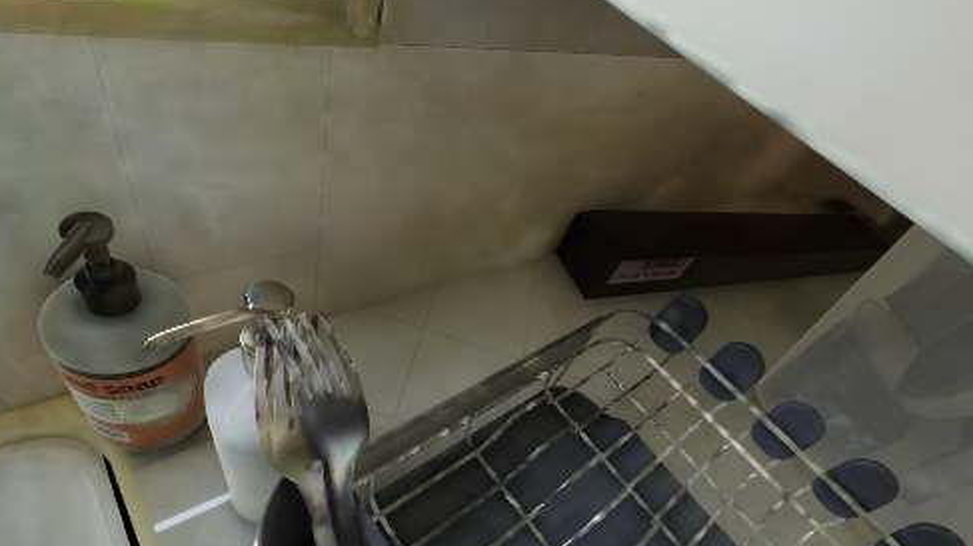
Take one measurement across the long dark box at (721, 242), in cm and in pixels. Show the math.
Physical span ~ 11.0 cm
Endpoints: (719, 212), (726, 285)
Span in the image = sqrt((726 - 719)**2 + (285 - 212)**2) = 73 px
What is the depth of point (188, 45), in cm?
24.2
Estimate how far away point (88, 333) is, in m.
0.264
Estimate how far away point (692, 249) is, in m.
0.643
